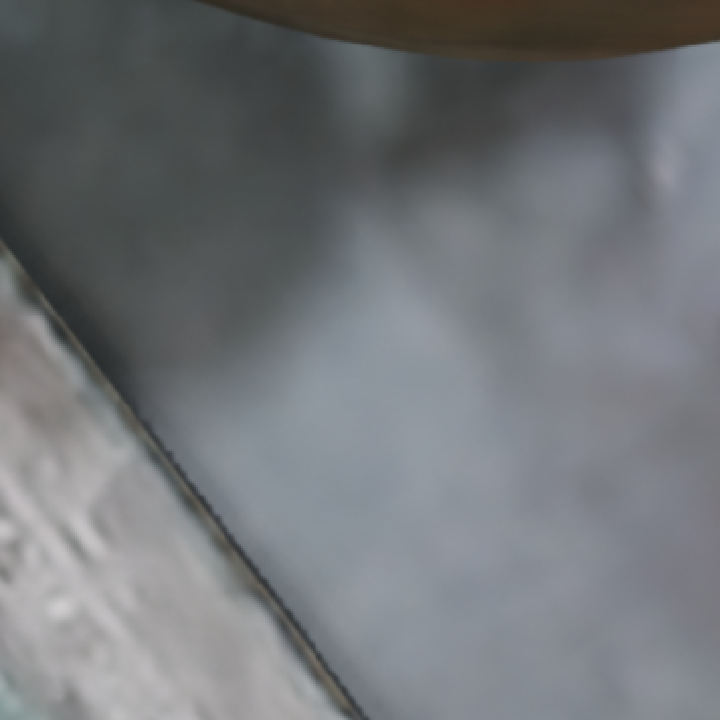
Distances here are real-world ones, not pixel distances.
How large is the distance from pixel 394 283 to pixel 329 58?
0.030 m

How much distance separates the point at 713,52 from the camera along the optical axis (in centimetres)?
18.7

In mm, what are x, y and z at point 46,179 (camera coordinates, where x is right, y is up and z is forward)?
(-41, 24, 186)

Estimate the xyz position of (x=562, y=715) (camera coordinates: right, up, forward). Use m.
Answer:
(0.028, -0.050, 0.194)

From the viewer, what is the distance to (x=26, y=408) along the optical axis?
0.592ft

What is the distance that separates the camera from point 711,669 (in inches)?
7.64

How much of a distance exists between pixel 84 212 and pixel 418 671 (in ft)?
0.252

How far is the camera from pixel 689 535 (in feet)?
0.631

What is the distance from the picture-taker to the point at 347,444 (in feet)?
0.623

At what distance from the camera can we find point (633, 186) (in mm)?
188

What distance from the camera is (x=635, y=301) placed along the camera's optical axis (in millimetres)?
189

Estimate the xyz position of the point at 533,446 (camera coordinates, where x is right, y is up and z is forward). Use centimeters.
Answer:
(2.3, -1.2, 19.1)

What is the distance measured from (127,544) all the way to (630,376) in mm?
70

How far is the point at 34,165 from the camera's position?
0.186m

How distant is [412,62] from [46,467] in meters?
0.070

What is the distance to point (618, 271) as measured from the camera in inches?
7.43
